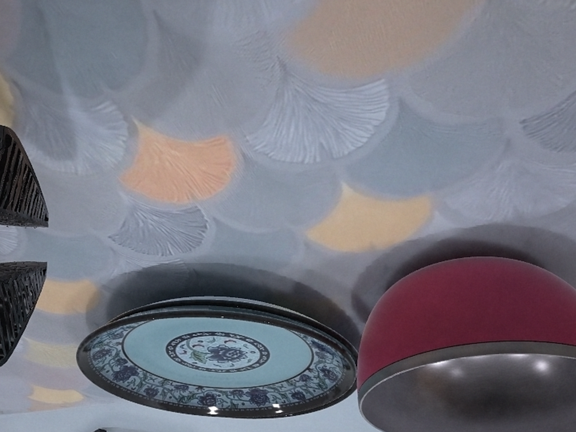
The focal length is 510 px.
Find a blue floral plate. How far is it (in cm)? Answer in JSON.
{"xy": [250, 359], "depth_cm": 35.1}
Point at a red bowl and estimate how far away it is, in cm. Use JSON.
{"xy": [558, 361], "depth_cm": 27.6}
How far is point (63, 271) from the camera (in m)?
0.303
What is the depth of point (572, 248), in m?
0.247
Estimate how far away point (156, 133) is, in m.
0.213
